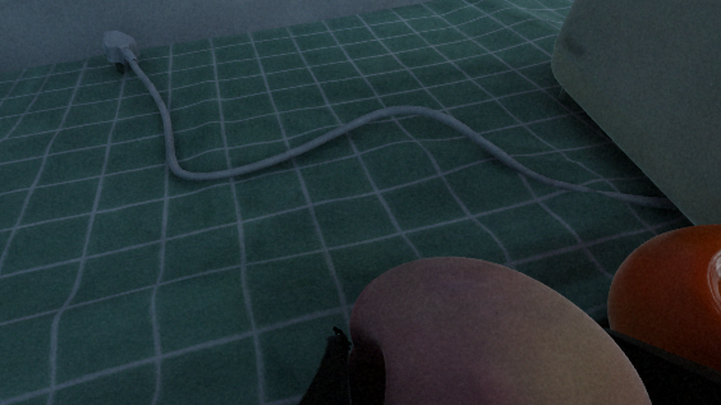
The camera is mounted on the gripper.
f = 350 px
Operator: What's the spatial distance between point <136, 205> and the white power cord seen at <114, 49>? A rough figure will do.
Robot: 8 in.
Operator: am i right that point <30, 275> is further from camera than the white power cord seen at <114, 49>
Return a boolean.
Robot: False
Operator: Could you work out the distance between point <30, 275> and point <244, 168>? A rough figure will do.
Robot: 6 in.
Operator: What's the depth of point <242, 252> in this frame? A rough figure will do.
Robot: 8 in.
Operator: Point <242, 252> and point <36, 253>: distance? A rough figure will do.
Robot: 5 in.
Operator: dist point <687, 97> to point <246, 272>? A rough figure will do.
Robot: 10 in.
